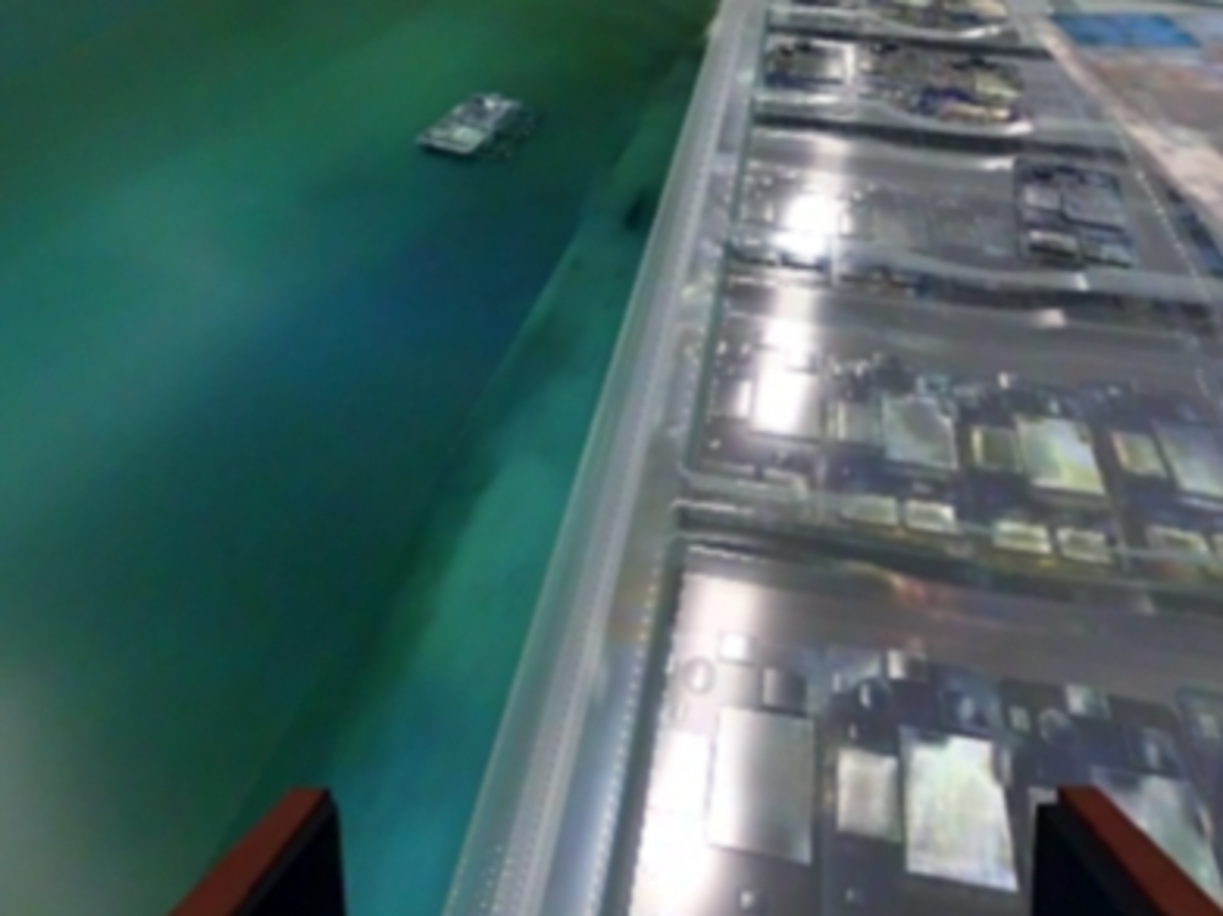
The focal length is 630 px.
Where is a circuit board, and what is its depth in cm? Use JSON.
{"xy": [1083, 214], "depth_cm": 20.5}
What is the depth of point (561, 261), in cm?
29.7
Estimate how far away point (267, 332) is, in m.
0.264
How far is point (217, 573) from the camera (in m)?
0.198
